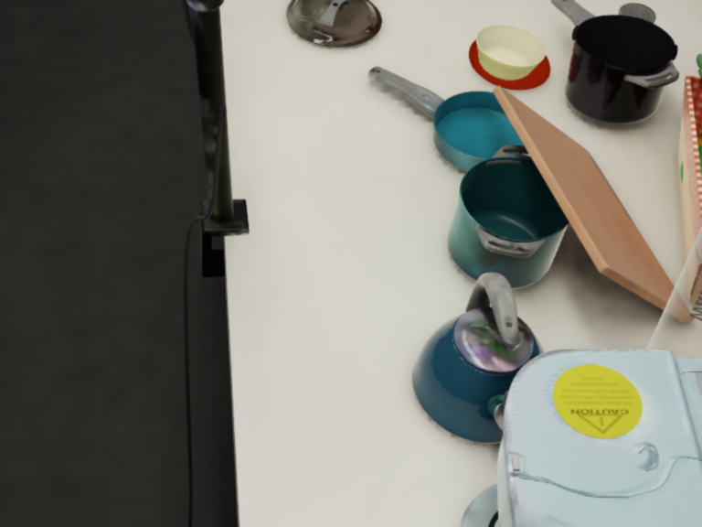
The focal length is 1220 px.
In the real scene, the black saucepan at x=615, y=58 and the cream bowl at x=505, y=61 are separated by 0.4 ft, point to point.
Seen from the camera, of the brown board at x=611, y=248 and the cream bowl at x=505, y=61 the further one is the cream bowl.
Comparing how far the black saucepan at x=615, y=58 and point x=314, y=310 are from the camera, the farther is the black saucepan at x=615, y=58.
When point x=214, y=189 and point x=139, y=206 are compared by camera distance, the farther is point x=139, y=206.
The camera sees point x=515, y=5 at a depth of 5.0 ft.
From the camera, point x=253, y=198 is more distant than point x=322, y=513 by 0.8 ft.
